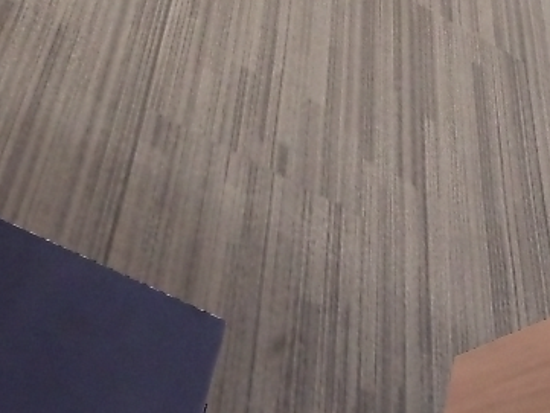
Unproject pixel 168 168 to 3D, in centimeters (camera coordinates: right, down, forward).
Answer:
(-12.7, -4.5, 103.2)

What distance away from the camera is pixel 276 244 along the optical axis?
42.48 inches

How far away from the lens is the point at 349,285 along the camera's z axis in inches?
44.07

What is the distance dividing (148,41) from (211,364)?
3.142 feet

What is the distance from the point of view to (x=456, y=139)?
55.02 inches

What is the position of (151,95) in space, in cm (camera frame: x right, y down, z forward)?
(-15.3, -13.9, 107.1)

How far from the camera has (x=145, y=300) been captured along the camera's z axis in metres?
0.193

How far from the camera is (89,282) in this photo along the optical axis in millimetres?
186

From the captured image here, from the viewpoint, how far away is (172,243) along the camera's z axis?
98.6 cm

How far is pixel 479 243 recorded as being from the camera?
51.46 inches

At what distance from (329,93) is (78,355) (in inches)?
43.99

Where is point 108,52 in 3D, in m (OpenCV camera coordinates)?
(-0.206, -0.193, 1.061)

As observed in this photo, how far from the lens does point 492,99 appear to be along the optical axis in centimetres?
151.0

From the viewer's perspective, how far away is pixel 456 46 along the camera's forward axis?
1528 millimetres

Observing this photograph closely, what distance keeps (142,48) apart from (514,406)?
579 mm
